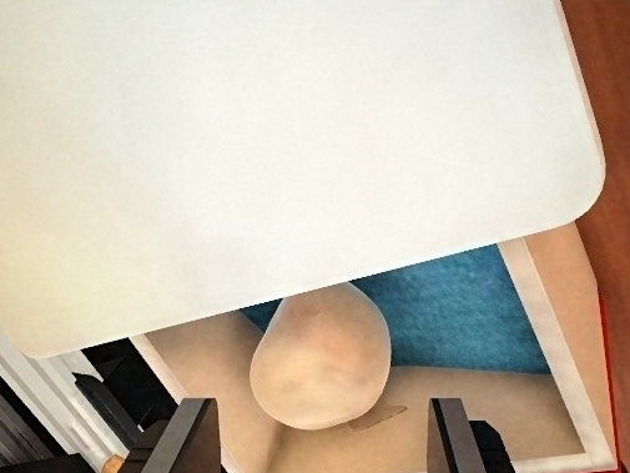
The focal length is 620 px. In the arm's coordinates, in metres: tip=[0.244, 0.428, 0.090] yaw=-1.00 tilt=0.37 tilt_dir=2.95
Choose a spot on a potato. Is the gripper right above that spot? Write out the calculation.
Potato: at (305, 372)
Where the gripper would land: (359, 350)
Error right in the picture ≈ -0.014 m
Error up in the picture ≈ -0.007 m
Picture right, in the arm's axes = (cos(yaw), sin(yaw)) = (cos(-1.00), sin(-1.00)) = (0.540, -0.841)
Picture up, in the arm's axes = (-sin(yaw), cos(yaw)) = (0.841, 0.540)
Move = error right × picture right + error up × picture up = -0.014 × (0.540, -0.841) + (-0.007) × (0.841, 0.540) = (-0.013, 0.008) m
New position = tip + move = (0.244, 0.428) + (-0.013, 0.008) = (0.231, 0.436) m
Distance to move = √((-0.013)² + 0.008²) = 0.015 m
Lined up (within 0.02 m)? 0.015 < 0.02, so yes
